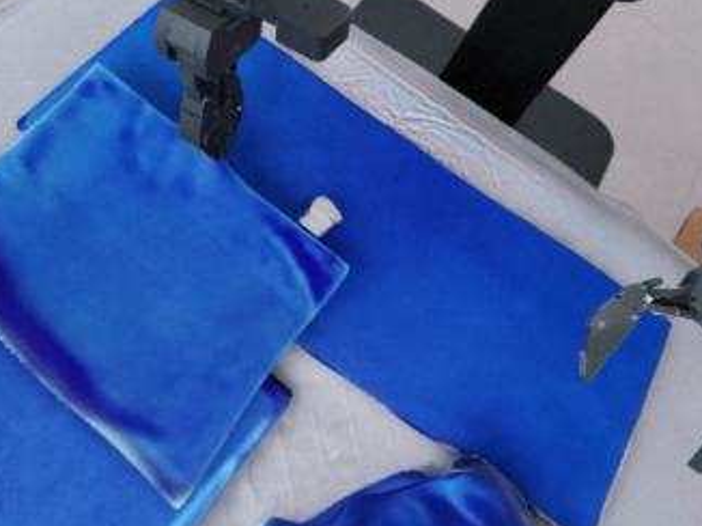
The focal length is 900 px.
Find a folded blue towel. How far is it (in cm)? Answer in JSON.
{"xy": [181, 296], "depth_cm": 84.8}
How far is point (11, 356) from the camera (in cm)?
77.8
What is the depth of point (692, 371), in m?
1.00
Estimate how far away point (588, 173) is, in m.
1.69
